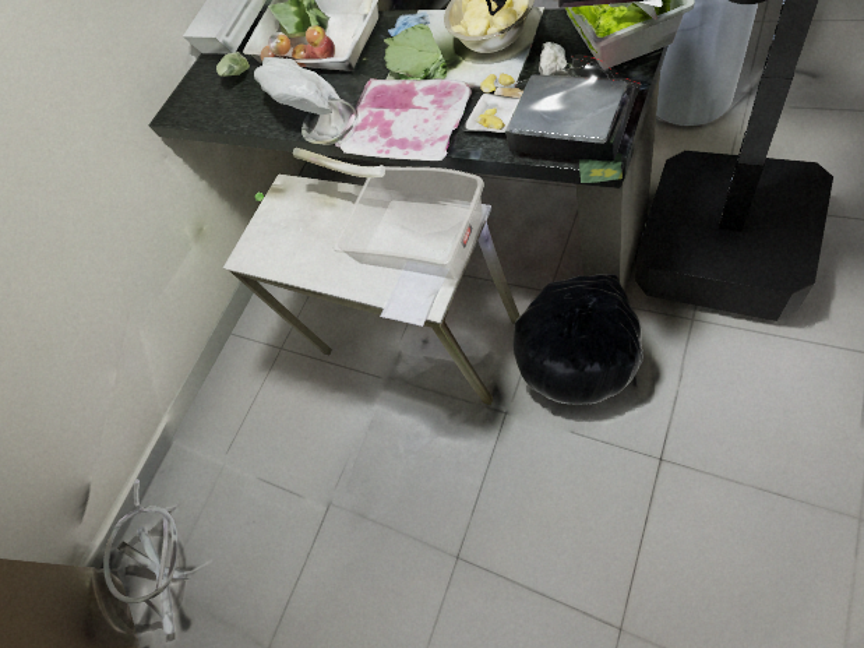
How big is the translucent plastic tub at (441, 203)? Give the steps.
Physical span ≈ 41.1 cm
Edge pixels: (353, 207), (477, 228)
Span in the image = sqrt((477 - 353)^2 + (228 - 207)^2) = 126 px
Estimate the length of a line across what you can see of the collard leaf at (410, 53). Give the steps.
Physical span ≈ 18.4 cm
Edge pixels: (386, 65), (435, 42)
Span in the image = sqrt((435 - 386)^2 + (65 - 42)^2) = 54 px
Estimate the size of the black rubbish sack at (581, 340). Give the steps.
Physical span ≈ 46.3 cm
Edge pixels: (515, 356), (640, 327)
Span in the image = sqrt((640 - 515)^2 + (356 - 327)^2) = 128 px
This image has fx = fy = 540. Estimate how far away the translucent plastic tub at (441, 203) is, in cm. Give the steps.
Depth = focal length * physical span / span in the image = 540 * 41.1 / 126 = 176.1 cm
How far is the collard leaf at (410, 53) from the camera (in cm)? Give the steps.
Depth = focal length * physical span / span in the image = 540 * 18.4 / 54 = 184.0 cm
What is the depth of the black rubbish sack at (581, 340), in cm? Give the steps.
Depth = focal length * physical span / span in the image = 540 * 46.3 / 128 = 195.3 cm
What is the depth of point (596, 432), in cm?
210.8
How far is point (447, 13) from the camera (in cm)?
178.8
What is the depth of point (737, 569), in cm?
178.9
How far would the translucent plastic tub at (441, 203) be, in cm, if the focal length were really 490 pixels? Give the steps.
Depth = focal length * physical span / span in the image = 490 * 41.1 / 126 = 159.8 cm
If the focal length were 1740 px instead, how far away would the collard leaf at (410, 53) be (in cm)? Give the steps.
Depth = focal length * physical span / span in the image = 1740 * 18.4 / 54 = 592.9 cm
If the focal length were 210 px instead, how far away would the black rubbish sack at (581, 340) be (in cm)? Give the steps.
Depth = focal length * physical span / span in the image = 210 * 46.3 / 128 = 76.0 cm
